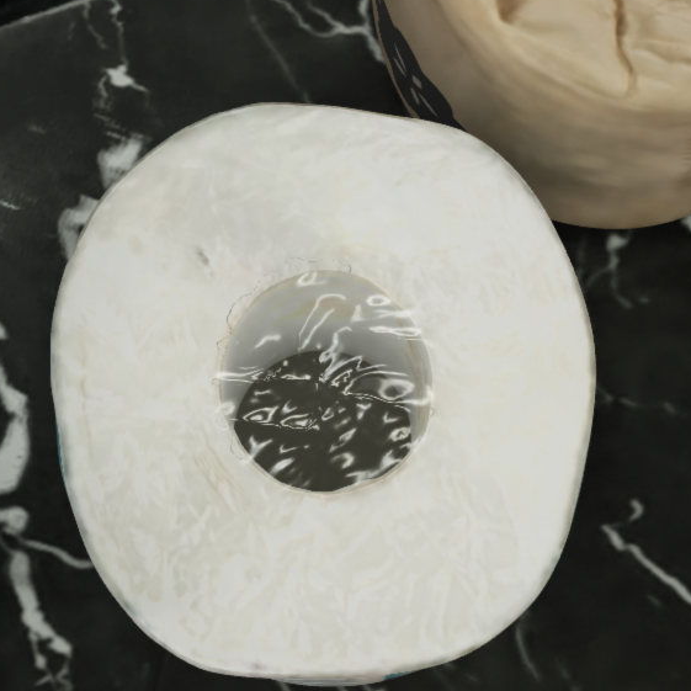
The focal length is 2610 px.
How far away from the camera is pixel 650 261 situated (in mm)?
602

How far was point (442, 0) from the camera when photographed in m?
0.498

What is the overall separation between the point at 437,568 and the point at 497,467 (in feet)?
0.071

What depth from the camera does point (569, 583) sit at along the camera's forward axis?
0.593 m

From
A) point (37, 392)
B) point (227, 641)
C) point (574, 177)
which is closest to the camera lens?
point (227, 641)

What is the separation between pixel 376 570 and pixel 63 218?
0.156m

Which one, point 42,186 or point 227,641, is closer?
point 227,641

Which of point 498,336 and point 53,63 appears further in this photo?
point 53,63

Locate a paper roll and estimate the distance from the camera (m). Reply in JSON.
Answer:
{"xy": [253, 425], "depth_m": 0.488}

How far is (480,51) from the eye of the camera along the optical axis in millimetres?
503

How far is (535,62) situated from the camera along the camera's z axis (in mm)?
489

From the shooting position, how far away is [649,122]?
0.499 m

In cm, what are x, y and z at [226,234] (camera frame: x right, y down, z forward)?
(-2.2, -2.1, 49.2)

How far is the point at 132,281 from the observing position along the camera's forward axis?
49.0 centimetres

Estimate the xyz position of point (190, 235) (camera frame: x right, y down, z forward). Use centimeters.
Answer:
(-2.9, -2.1, 49.2)

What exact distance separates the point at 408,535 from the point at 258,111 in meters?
0.085

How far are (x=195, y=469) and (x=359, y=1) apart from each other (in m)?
0.165

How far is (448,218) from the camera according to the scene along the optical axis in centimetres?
49.2
